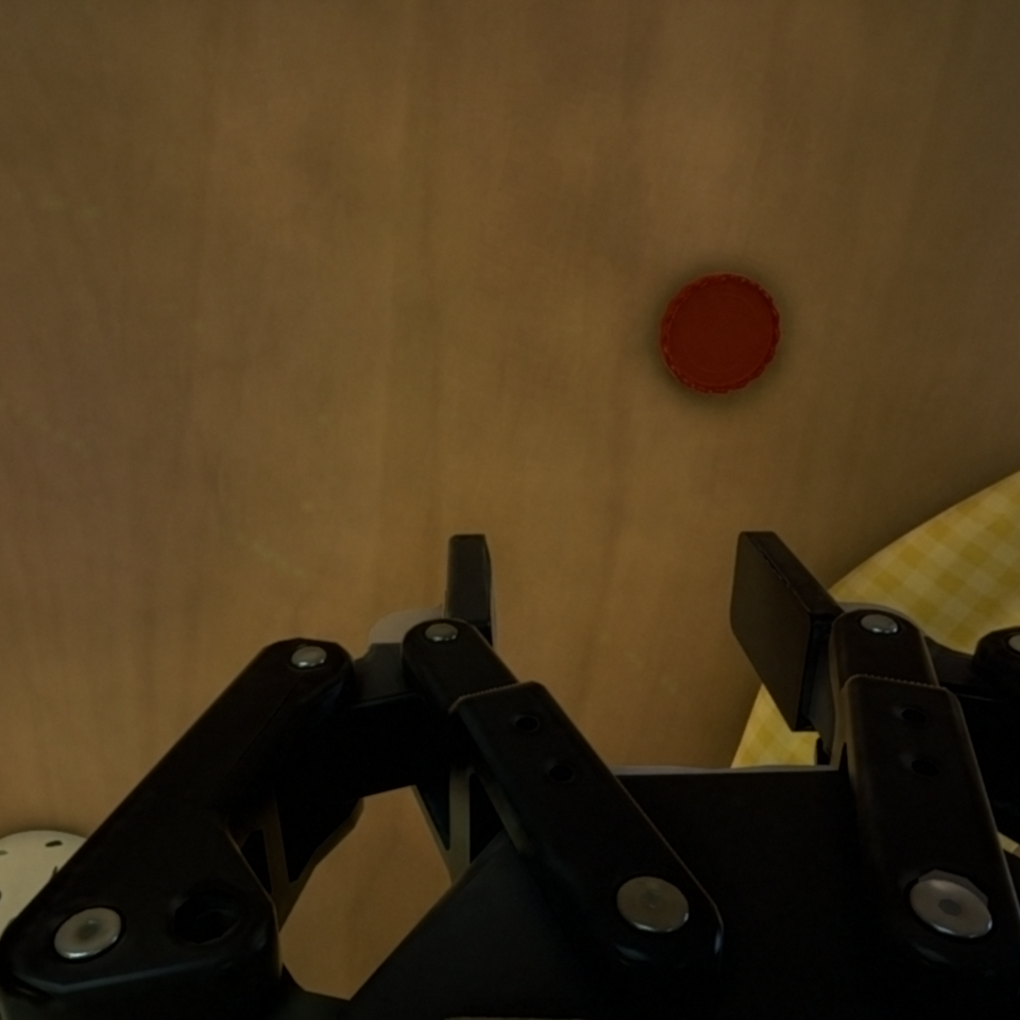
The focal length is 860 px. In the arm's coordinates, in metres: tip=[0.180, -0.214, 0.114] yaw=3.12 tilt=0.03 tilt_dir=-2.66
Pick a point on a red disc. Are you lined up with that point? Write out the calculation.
Red disc: at (724, 332)
Where the gripper would land: (558, 460)
Error right in the picture ~ 0.042 m
Error up in the picture ~ 0.037 m
Picture right, in the arm's axes = (cos(yaw), sin(yaw)) = (cos(3.12), sin(3.12)) = (-1.000, 0.022)
Picture up, in the arm's axes = (-sin(yaw), cos(yaw)) = (-0.022, -1.000)
Move = error right * picture right + error up * picture up = 0.042 * (-1.000, 0.022) + 0.037 * (-0.022, -1.000) = (-0.043, -0.036) m
Target = tip + move = (0.180, -0.214) + (-0.043, -0.036) = (0.137, -0.250) m
Length of the move = sqrt((-0.043)**2 + (-0.036)**2) = 0.056 m
Lined up (within 0.02 m)? 0.056 >= 0.02, so no
